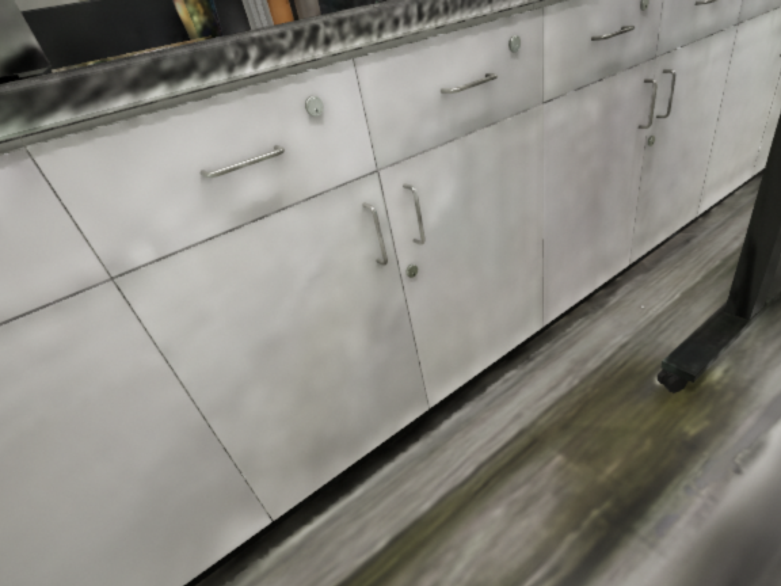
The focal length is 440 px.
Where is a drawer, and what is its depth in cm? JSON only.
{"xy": [176, 158], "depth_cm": 53.0}
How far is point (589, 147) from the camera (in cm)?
100.3
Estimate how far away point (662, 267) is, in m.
1.50
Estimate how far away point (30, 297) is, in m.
0.50
